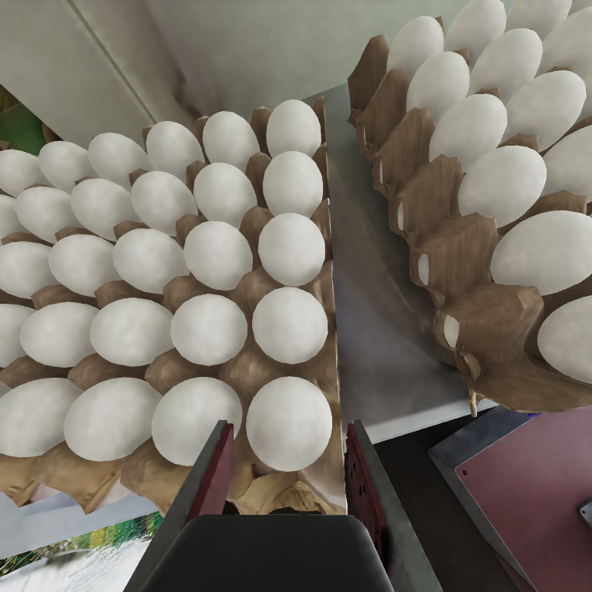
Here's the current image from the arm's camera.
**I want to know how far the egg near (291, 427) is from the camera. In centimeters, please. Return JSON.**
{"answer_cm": 10.9}

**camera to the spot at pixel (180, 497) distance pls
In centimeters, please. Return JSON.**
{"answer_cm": 7.4}

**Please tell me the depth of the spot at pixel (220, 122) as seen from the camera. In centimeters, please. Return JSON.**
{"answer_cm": 18.4}

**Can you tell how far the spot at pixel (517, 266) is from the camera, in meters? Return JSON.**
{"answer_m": 0.139}

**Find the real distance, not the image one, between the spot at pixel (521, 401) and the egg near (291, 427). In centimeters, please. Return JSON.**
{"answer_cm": 11.4}

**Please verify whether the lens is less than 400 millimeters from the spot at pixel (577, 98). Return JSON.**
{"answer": true}

